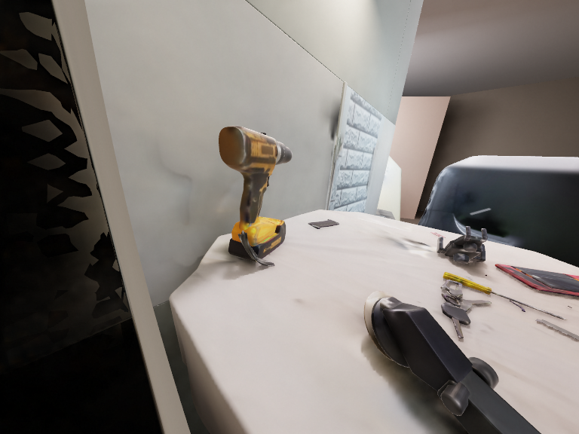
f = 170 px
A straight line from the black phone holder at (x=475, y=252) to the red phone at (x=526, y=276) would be 8.2 centimeters long.
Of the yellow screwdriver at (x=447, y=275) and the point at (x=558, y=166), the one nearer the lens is the yellow screwdriver at (x=447, y=275).
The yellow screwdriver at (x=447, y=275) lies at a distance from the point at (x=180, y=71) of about 58.2 centimeters.
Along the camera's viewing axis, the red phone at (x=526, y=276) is 31.7 centimeters out.
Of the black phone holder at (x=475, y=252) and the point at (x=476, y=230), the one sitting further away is the point at (x=476, y=230).
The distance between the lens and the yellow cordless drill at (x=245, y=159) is 25.4 centimeters.
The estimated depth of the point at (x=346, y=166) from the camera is 83.7 centimeters.
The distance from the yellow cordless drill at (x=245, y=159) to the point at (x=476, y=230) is 121.0 centimeters.
